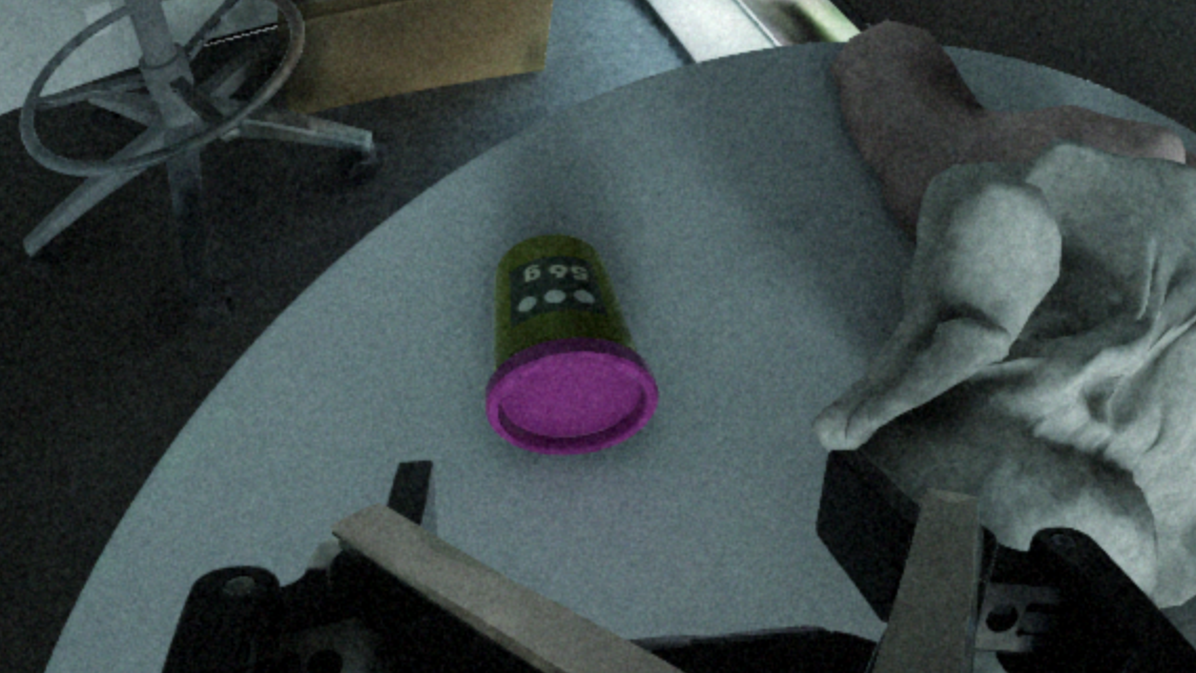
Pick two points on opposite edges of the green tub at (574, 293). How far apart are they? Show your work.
Real size ≈ 3.7 cm
Edges: (494, 305), (615, 288)
Apparent size = √((615 − 494)² + (305 − 288)²) = 122 px
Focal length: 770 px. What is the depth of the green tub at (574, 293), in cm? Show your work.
Depth = focal length × real size ÷ apparent size = 770 × 3.7 ÷ 122 = 23.4 cm
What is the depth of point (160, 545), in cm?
22.4
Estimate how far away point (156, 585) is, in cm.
21.8
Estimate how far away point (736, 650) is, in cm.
9.6
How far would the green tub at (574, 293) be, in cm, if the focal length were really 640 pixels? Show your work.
Depth = focal length × real size ÷ apparent size = 640 × 3.7 ÷ 122 = 19.4 cm
